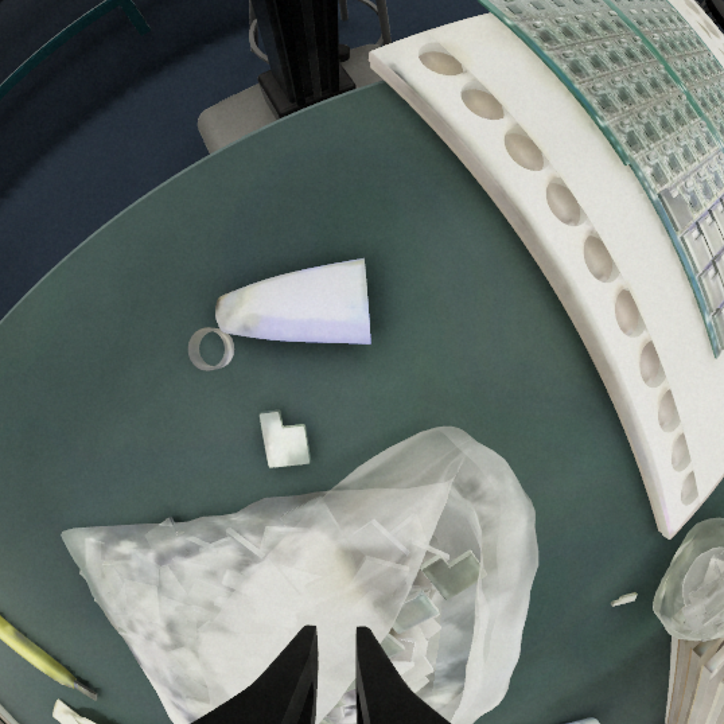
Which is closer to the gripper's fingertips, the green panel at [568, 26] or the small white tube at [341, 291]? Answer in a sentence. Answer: It's the small white tube.
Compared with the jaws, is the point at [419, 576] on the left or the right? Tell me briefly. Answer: Hmm, right.
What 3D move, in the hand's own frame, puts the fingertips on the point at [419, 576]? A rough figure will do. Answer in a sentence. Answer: Using the gripper's own axes, the move from the fingertips to the point at [419, 576] is 3cm right, 2cm down and 6cm forward.
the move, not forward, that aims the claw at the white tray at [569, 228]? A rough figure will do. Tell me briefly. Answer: 9cm right and 12cm up.
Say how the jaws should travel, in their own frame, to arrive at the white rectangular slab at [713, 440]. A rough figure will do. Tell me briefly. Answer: Roughly 20cm right, 3cm up and 6cm forward.
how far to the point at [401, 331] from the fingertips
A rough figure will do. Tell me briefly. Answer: 11cm from the fingertips.
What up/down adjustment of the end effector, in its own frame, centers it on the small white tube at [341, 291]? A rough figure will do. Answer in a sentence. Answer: Shift 9cm up.
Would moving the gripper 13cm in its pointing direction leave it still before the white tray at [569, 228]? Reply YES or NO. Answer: NO
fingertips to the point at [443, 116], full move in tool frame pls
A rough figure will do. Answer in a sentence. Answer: The gripper should go 4cm right, 17cm up and 5cm forward.
